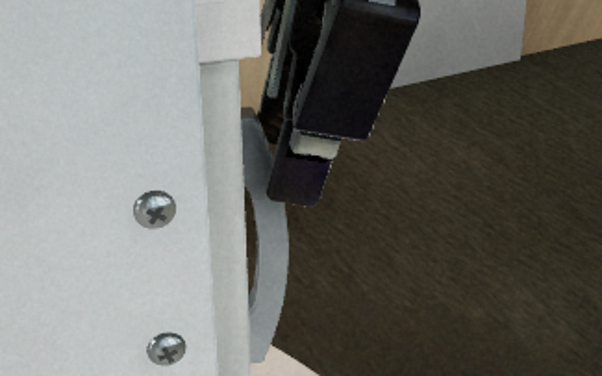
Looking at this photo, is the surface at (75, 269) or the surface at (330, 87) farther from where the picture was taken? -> surface at (330, 87)
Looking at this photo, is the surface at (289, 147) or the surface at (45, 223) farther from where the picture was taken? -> surface at (289, 147)
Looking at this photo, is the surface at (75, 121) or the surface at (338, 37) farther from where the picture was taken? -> surface at (338, 37)
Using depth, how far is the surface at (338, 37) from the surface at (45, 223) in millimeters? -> 177
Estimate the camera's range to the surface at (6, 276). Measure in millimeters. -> 185
